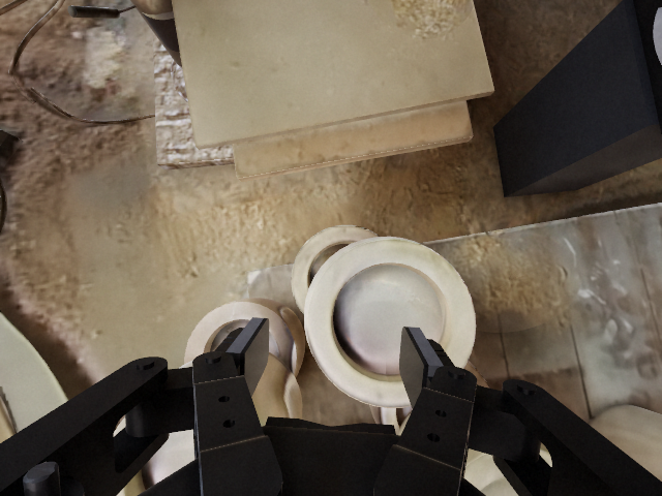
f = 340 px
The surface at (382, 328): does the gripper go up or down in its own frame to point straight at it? down
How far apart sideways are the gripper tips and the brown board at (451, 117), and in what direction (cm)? 11.8 right
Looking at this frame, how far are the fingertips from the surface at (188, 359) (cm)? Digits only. 28.6
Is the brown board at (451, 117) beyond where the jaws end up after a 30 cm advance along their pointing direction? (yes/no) No
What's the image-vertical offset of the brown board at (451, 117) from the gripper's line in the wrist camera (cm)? 14.8 up
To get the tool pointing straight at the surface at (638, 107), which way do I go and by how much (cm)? 31.3 right and 15.7 up
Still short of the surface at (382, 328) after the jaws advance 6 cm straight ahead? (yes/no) Yes
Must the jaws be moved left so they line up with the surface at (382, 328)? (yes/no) No
